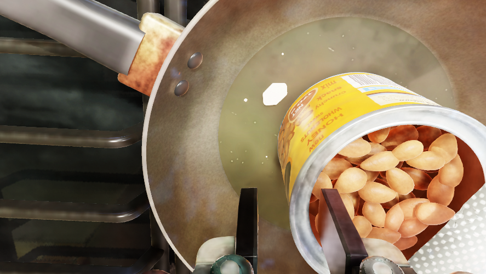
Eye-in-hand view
**Question:** Tell me which of the flat white hexagon at [275, 95] and the stove grate at [22, 207] is more distant from the lens.
**Answer:** the stove grate

**Question:** Tell me how wide the flat white hexagon at [275, 95] is.
**Answer:** about 0.5 inches

